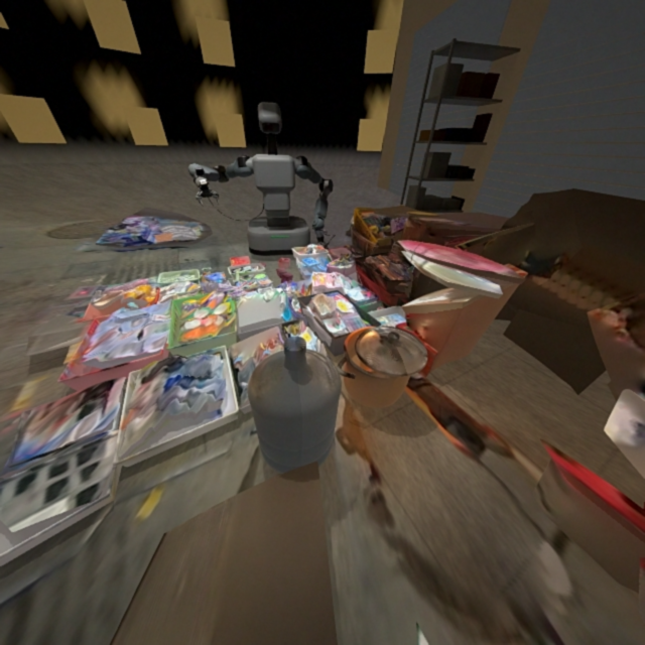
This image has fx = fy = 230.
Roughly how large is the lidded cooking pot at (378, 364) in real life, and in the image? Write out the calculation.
Actual size ≈ 35.2 cm
Edge pixels: (350, 395), (404, 329)
Size in the image = √((404 − 350)² + (395 − 329)²) = 85 px
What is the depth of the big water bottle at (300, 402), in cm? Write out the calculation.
Actual size ≈ 24.7 cm
Edge pixels: (253, 414), (340, 393)
Size in the image = √((340 − 253)² + (414 − 393)²) = 89 px
Depth = focal length × actual size / size in the image = 230 × 24.7 / 89 = 63.8 cm
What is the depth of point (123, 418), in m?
0.848
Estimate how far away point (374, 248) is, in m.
1.854
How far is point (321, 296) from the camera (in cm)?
129.2
